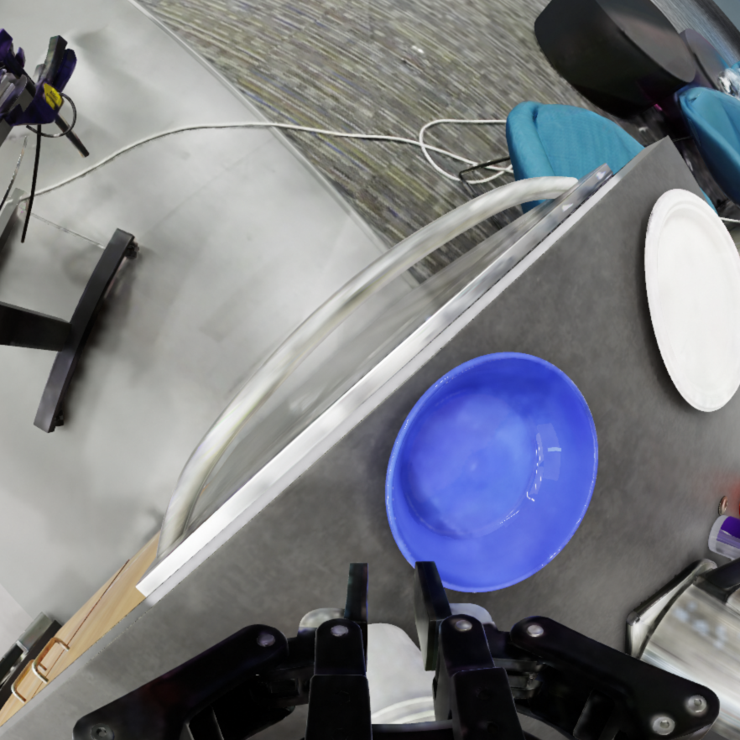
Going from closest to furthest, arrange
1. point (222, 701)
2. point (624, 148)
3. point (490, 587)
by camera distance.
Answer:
1. point (222, 701)
2. point (490, 587)
3. point (624, 148)

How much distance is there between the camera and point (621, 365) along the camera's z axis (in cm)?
28.0

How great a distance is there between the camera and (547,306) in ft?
0.865

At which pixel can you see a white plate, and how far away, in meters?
(718, 342), 0.318 meters

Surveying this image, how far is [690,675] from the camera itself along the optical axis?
21.0cm

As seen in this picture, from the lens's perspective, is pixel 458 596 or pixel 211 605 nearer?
pixel 211 605

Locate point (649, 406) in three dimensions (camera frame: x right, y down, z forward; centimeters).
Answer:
(24.5, 2.8, 28.9)

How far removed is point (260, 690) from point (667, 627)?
0.420 metres

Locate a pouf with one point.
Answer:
[597,35]

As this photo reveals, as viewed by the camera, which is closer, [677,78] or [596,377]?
[596,377]

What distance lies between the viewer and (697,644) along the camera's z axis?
22.4 centimetres

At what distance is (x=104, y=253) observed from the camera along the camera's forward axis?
886 millimetres

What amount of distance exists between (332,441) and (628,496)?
25.9 centimetres

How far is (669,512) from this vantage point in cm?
30.0

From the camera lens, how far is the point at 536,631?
0.079 meters

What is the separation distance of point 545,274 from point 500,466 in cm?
14.0

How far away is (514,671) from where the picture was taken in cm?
7.7

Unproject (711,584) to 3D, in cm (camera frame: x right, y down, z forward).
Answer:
(35.6, 21.4, 26.2)

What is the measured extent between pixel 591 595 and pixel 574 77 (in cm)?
190.3
